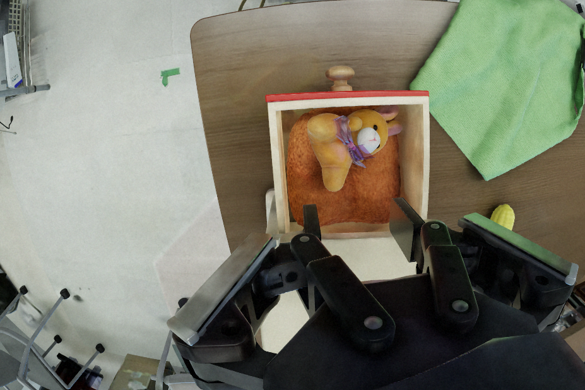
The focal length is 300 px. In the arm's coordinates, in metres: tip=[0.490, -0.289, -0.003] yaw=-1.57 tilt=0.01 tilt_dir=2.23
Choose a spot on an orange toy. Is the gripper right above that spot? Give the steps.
Orange toy: at (338, 142)
Going straight down, the gripper lands at: (342, 187)
Offset right in the image ≈ -0.001 m
Offset up in the image ≈ 0.033 m
Image right, in the arm's axes = (cos(yaw), sin(yaw)) = (cos(-1.57), sin(-1.57)) = (0.001, -1.000)
Image up, in the arm's axes = (-sin(yaw), cos(yaw)) = (1.000, 0.001)
Move = offset right × image right + offset up × image up = -0.001 × (0.001, -1.000) + 0.033 × (1.000, 0.001) = (0.033, 0.001) m
Goal = tip + move = (0.490, -0.289) + (0.033, 0.001) = (0.523, -0.288) m
Length of the move = √(0.033² + 0.001²) = 0.033 m
Lined up (within 0.02 m)? 0.033 ≥ 0.02, so no
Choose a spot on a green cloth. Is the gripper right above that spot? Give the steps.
Green cloth: at (478, 74)
Going straight down, the gripper lands at: (342, 187)
Offset right in the image ≈ 0.162 m
Offset up in the image ≈ 0.084 m
Image right, in the arm's axes = (cos(yaw), sin(yaw)) = (cos(-1.57), sin(-1.57)) = (0.001, -1.000)
Image up, in the arm's axes = (-sin(yaw), cos(yaw)) = (1.000, 0.001)
Move = offset right × image right + offset up × image up = 0.162 × (0.001, -1.000) + 0.084 × (1.000, 0.001) = (0.084, -0.162) m
Goal = tip + move = (0.490, -0.289) + (0.084, -0.162) = (0.574, -0.451) m
Length of the move = √(0.084² + (-0.162)²) = 0.182 m
Lined up (within 0.02 m)? 0.182 ≥ 0.02, so no
